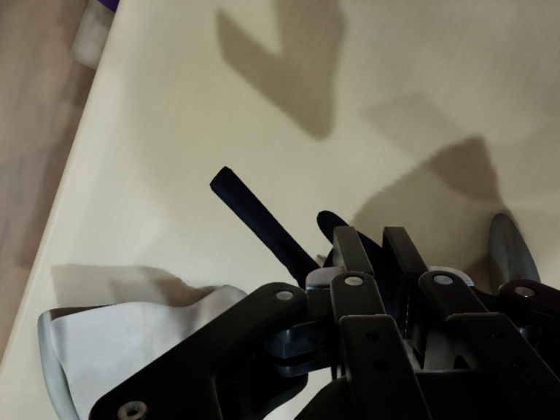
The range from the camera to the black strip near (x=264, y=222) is 26.6 centimetres.
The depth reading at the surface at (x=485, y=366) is 9.0 centimetres.
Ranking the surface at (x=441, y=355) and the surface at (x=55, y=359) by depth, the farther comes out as the surface at (x=55, y=359).
